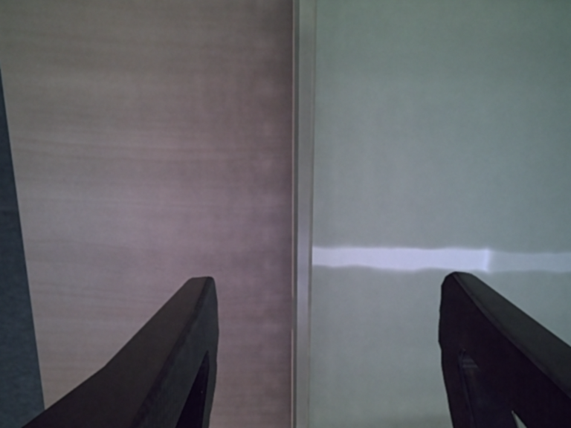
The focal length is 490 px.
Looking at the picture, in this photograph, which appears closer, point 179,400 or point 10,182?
point 179,400

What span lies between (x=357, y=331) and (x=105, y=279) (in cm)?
11.4

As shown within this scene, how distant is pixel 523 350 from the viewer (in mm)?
67

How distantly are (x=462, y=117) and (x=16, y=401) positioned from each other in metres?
1.05

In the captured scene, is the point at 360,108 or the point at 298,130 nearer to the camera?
the point at 298,130

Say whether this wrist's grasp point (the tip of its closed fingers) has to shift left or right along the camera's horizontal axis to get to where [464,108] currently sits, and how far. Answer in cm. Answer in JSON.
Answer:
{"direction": "right", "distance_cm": 6.1}

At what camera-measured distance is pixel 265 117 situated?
191 millimetres

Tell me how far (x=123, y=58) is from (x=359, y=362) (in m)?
0.17

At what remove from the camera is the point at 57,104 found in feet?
0.60

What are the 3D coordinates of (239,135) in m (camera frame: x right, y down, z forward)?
(-0.018, -0.031, 0.193)

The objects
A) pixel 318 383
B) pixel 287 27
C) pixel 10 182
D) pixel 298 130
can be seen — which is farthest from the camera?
pixel 10 182

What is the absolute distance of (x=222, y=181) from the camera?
0.652 feet

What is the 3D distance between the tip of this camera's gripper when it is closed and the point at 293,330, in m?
0.03

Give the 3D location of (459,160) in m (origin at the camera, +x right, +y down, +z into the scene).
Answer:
(0.071, -0.022, 0.200)

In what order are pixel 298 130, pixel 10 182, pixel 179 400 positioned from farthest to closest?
1. pixel 10 182
2. pixel 298 130
3. pixel 179 400

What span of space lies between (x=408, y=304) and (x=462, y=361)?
13.5cm

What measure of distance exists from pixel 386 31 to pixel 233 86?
0.06 meters

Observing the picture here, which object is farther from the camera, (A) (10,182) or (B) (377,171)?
(A) (10,182)

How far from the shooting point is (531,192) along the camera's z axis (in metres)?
0.21

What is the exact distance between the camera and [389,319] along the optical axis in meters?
0.22

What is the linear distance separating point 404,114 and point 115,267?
0.13 meters

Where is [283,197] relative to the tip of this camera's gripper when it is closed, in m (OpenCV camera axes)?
(-0.010, -0.024, 0.103)

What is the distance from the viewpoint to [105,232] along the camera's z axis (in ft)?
0.66

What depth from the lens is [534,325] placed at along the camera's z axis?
7.5 cm

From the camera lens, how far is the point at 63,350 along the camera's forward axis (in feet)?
0.72

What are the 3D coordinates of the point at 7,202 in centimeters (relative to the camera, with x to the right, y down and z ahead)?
(-46.4, -1.9, 82.2)

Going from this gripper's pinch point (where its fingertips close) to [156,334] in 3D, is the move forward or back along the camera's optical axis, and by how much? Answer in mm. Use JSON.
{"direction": "back", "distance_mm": 28}
